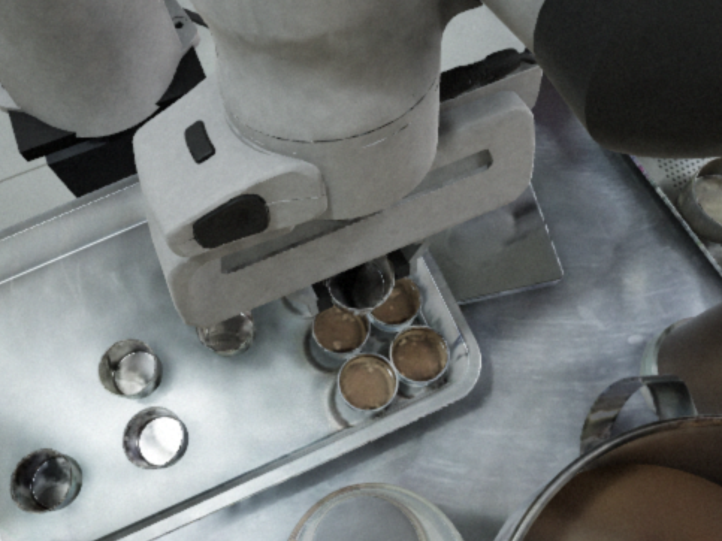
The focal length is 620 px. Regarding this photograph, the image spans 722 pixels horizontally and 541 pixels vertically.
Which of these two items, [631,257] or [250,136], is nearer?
[250,136]

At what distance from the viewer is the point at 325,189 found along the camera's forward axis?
0.801ft

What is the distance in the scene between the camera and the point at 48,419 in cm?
44.4

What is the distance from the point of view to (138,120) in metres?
0.531

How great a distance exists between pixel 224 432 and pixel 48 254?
0.672 ft

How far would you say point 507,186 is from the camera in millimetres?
336

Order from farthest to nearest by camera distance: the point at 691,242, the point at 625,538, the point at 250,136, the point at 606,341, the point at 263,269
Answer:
the point at 691,242 → the point at 606,341 → the point at 625,538 → the point at 263,269 → the point at 250,136

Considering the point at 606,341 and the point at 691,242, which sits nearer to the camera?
the point at 606,341

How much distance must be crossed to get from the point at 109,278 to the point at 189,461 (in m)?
0.159

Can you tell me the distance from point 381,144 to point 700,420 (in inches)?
7.67

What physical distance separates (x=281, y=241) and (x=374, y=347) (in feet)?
0.630

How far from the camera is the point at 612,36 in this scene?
150 mm

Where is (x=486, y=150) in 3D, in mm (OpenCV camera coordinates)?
(61, -58, 309)

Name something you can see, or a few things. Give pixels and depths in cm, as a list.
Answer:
- small empty cup (129, 371): 45.7 cm
- filled small cup (420, 362): 44.8 cm

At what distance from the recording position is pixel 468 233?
48.8cm

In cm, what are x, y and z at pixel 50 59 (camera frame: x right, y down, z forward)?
(-23.1, -15.7, 45.8)

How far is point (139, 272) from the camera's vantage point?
19.21 inches

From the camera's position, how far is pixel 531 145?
1.043ft
